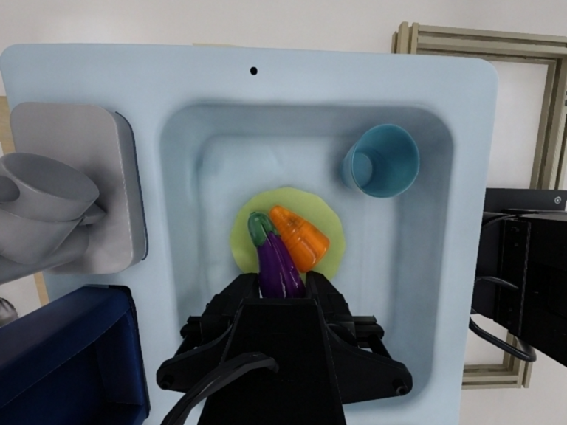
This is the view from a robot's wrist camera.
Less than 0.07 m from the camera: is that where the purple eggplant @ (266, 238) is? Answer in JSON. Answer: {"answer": false}
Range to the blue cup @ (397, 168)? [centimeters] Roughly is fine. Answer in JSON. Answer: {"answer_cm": 12}
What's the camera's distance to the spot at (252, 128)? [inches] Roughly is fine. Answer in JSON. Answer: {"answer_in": 5}
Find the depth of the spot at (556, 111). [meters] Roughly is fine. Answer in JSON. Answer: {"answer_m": 0.24}
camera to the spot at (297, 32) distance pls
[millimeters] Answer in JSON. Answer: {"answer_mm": 229}
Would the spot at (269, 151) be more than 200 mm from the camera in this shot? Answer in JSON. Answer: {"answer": false}
